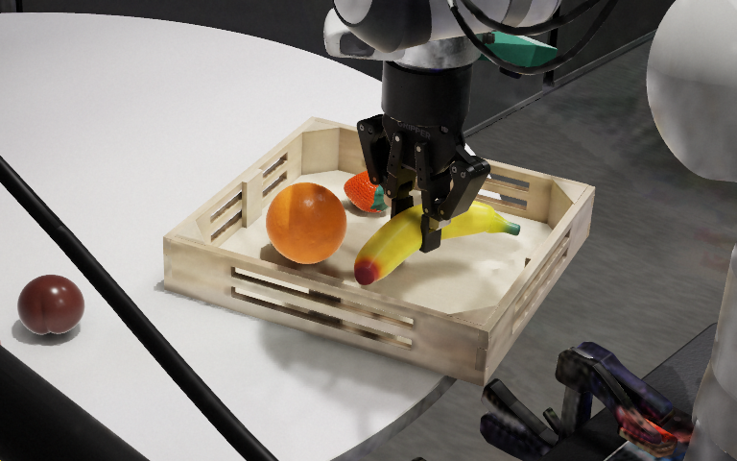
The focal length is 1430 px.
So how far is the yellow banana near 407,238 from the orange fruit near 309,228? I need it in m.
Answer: 0.09 m
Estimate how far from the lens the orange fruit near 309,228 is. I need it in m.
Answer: 1.24 m
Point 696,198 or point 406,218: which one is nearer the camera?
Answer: Point 406,218
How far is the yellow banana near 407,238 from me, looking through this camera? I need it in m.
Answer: 1.23 m
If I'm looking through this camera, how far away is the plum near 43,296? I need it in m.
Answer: 1.15 m
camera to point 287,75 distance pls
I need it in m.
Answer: 1.66 m
